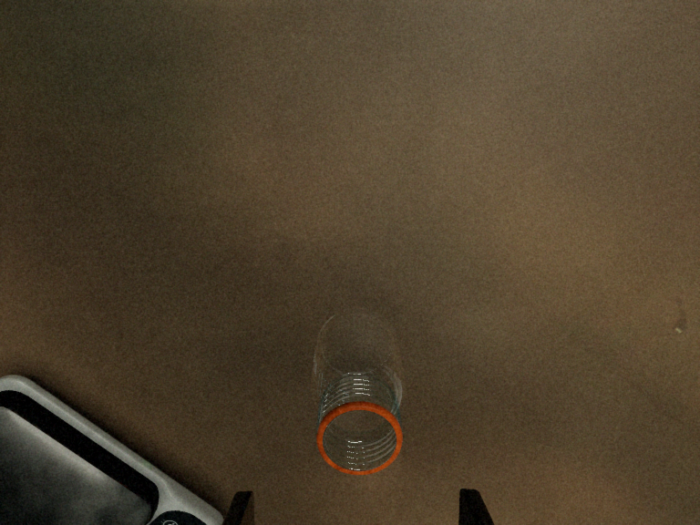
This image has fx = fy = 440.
Q1. Give me the depth of the clear glass bottle at (x=367, y=396). Give it in meters. Leave out the unit.
A1. 0.214

Q2. From the camera, how far is the spot at pixel (x=133, y=410)? Give it in meters. Leave out the unit.
A2. 0.327

Q3. What is the depth value of the spot at pixel (x=181, y=491)? Give it in meters. Leave out the unit.
A3. 0.331

Q4. How far from the camera would you say the spot at pixel (x=161, y=88) is? Give it in meters. Leave out the unit.
A4. 0.257

